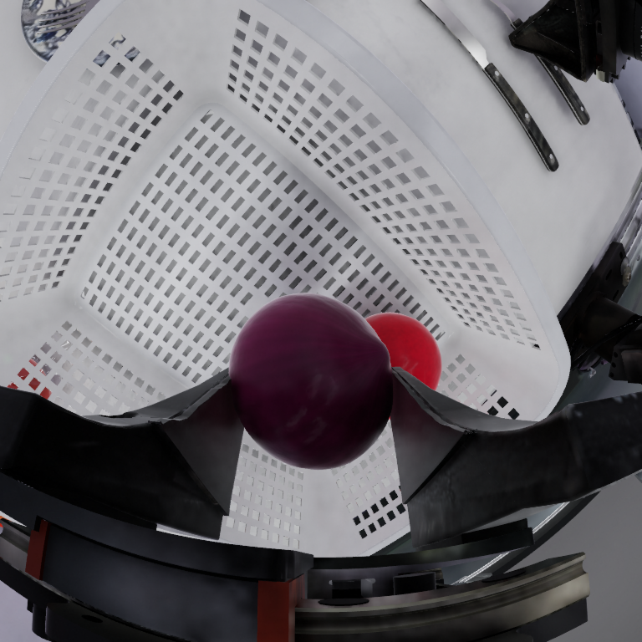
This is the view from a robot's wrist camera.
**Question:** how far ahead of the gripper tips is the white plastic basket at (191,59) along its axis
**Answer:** Around 110 millimetres forward.

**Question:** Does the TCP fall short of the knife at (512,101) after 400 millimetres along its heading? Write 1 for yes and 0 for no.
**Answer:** 0

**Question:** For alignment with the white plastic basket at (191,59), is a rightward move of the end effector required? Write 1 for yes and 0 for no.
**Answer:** 0

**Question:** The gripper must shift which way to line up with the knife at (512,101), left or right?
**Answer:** right

